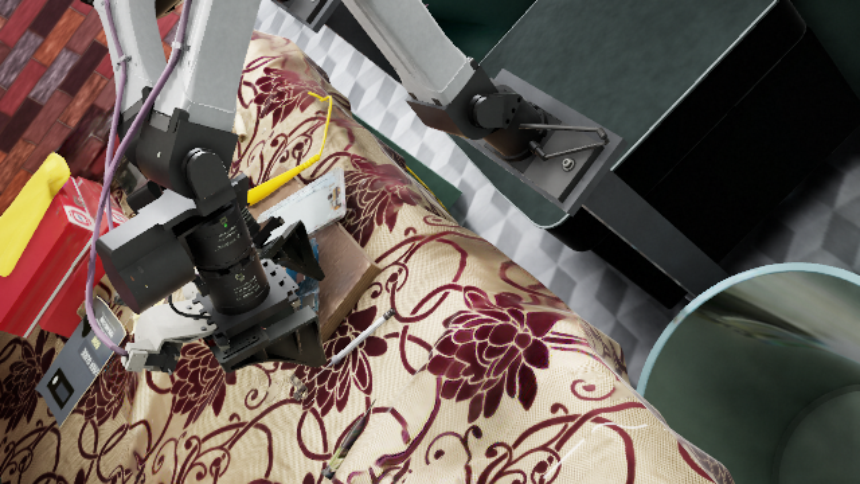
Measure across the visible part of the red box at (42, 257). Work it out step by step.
Actual span ~ 9.0 cm
Edge pixels: (25, 246), (69, 276)
Apparent span = sqrt((69 - 25)**2 + (276 - 246)**2) = 53 px
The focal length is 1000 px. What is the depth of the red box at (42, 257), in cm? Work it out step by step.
Distance = focal length * actual span / apparent span = 1000 * 9.0 / 53 = 169.8 cm
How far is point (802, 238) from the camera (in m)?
1.627
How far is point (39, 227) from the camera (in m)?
1.642
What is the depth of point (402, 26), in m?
0.959
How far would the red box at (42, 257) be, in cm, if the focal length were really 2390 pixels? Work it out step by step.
Distance = focal length * actual span / apparent span = 2390 * 9.0 / 53 = 405.8 cm
